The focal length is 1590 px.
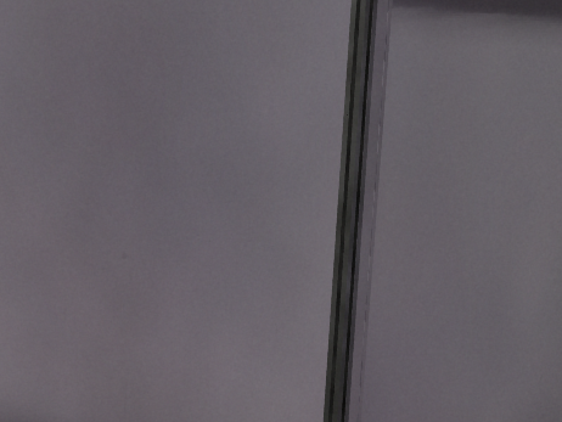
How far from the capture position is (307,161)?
8.466ft

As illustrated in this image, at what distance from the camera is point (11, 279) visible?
312.4cm

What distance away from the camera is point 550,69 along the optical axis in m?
2.813

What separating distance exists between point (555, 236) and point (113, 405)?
0.875 meters

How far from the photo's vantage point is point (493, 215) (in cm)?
274.2

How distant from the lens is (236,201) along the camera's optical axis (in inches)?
106.07

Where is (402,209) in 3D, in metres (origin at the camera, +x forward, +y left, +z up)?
(2.546, -0.195, 0.002)

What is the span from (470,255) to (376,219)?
27.7 cm

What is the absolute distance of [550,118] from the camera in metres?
2.835

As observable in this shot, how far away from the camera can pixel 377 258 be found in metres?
2.516

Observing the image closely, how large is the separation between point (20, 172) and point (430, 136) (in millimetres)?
904

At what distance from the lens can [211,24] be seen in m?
2.711

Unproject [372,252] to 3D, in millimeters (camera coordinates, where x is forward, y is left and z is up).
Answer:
(2497, -145, -65)

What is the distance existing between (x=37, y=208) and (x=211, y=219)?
1.543 feet

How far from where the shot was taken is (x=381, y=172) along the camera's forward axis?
2492 mm

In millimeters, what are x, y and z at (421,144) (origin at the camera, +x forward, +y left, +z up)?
(2560, -227, 108)
